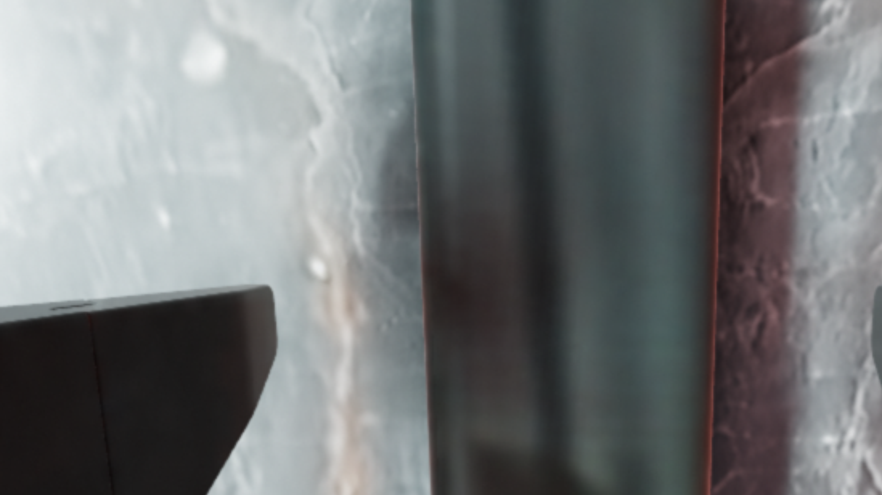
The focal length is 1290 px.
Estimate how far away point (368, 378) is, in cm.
21.4
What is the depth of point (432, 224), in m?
0.176
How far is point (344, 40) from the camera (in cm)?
19.7
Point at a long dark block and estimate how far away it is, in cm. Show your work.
Pixel: (559, 270)
Endpoints: (416, 133), (721, 133)
Size in the image = 721 − 416 = 305 px
True size ≈ 4.1 cm
Distance = focal length × true size / size in the image = 1290 × 4.1 / 305 = 17.3 cm
